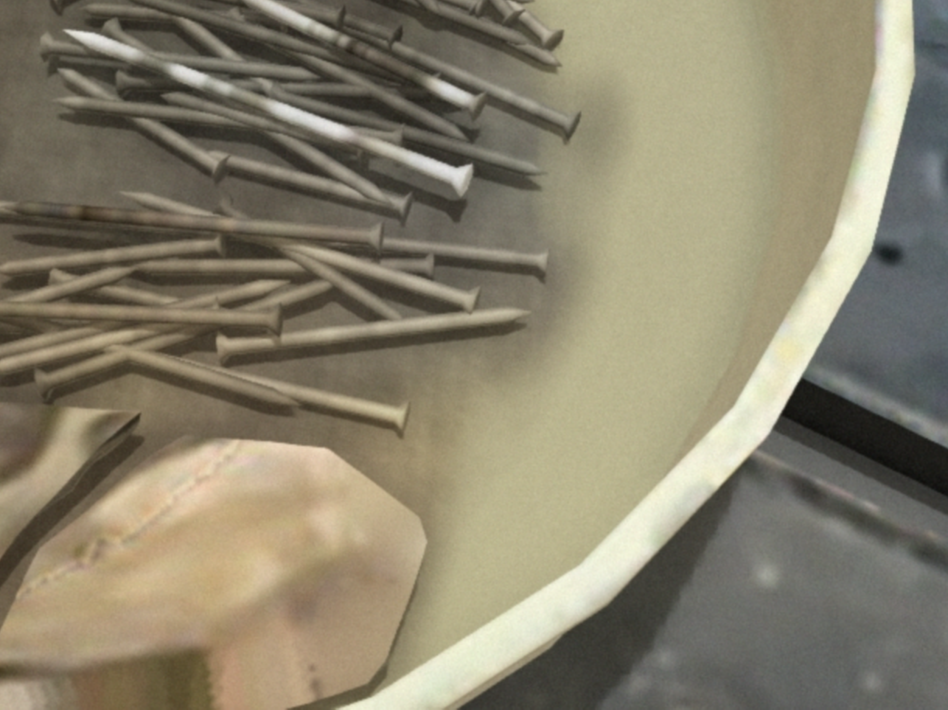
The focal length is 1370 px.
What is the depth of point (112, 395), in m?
0.218
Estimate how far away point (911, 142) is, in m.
0.246
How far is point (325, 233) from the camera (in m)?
0.218
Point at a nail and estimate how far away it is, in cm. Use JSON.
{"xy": [28, 309], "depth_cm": 21.4}
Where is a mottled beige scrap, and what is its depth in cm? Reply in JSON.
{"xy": [328, 572], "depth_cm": 19.5}
